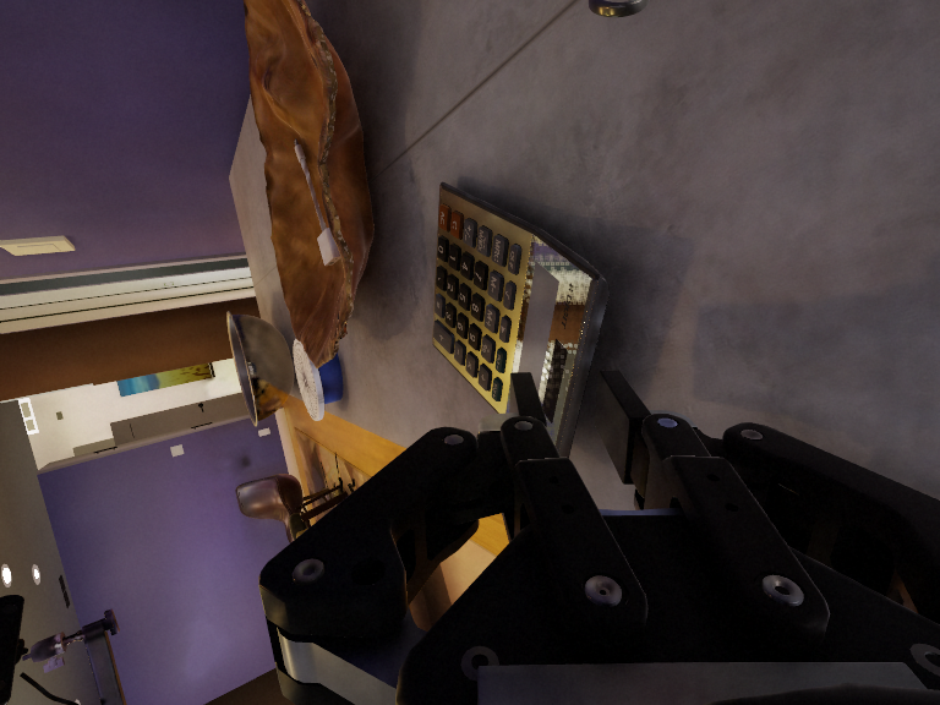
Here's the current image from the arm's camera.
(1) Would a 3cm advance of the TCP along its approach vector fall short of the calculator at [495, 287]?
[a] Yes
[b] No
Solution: a
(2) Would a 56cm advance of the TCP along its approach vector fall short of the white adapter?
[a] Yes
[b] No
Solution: b
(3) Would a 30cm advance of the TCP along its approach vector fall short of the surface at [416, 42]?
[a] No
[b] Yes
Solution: a
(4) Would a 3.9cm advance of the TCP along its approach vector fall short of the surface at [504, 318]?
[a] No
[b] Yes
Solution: b
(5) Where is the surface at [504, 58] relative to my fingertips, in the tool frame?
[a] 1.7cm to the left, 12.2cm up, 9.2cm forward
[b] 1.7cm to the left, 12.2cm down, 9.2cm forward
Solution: a
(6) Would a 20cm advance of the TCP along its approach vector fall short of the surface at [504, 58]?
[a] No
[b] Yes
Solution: a
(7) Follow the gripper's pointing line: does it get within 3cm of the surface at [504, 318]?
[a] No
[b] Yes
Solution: b
